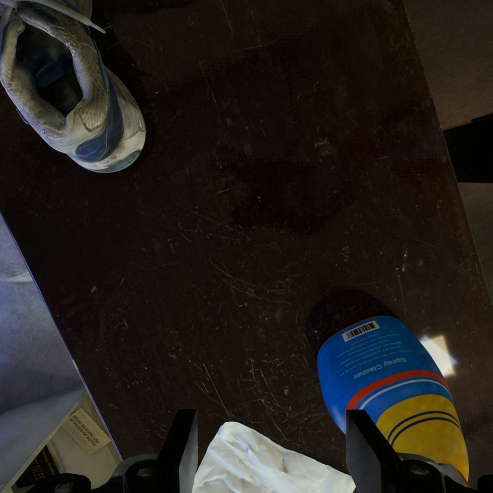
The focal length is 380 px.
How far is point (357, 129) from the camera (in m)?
0.405
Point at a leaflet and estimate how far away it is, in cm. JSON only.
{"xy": [88, 436], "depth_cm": 128.0}
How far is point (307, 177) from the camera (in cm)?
41.6
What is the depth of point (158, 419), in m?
0.475
